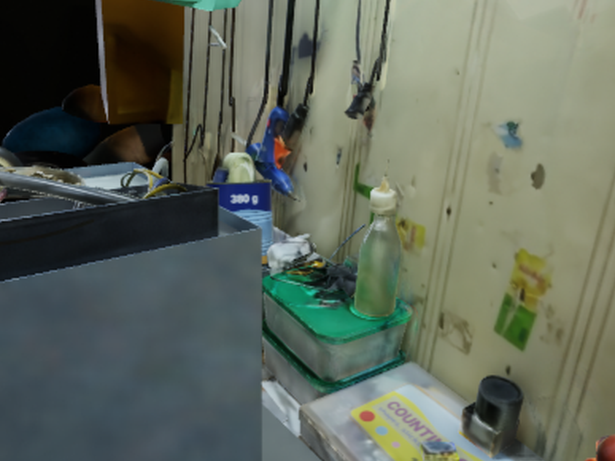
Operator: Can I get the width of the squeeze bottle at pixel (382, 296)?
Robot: 5.1 cm
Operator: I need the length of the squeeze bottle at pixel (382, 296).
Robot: 13.3 cm
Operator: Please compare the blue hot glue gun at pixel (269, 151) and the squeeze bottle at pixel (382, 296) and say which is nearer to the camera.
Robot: the squeeze bottle
